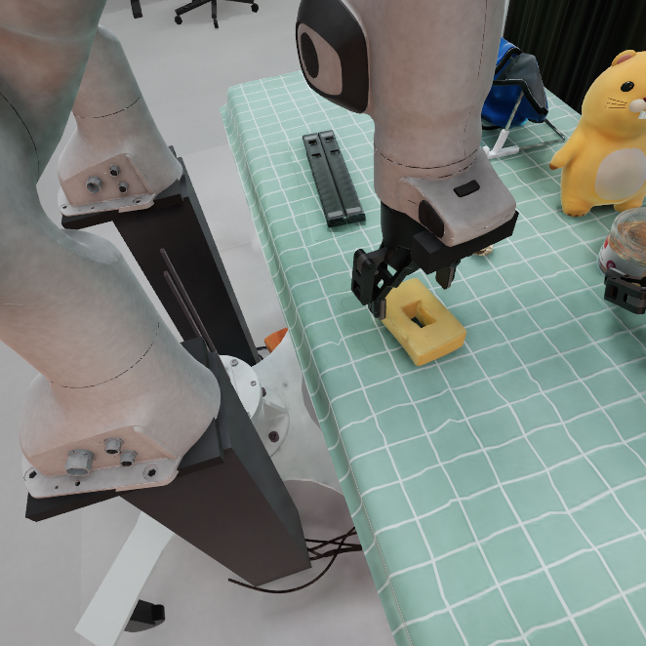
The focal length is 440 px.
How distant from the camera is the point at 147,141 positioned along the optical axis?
74.8 centimetres

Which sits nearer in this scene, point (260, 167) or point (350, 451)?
point (350, 451)

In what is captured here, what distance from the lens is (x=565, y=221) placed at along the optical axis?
2.168 ft

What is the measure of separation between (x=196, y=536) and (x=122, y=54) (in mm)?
728

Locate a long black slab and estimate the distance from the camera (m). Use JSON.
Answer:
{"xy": [345, 197], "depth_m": 0.723}

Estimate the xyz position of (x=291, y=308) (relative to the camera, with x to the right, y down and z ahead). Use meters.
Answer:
(-0.046, -0.020, 0.651)

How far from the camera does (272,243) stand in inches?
28.79

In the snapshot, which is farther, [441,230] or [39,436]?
[39,436]

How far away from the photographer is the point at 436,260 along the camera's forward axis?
1.213ft

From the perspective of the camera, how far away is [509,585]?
14.90 inches

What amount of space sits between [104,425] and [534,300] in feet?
1.701

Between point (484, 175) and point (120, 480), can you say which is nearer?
point (484, 175)

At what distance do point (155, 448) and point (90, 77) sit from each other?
0.538m

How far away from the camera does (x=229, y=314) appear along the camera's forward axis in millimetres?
1053

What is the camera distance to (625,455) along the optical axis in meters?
0.438

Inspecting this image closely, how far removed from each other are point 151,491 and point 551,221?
661mm

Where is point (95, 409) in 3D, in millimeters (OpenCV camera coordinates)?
(-205, 78, 400)

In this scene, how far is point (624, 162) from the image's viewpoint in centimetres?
59.5

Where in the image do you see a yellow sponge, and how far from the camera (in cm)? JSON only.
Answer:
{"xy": [405, 307], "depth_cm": 55.4}
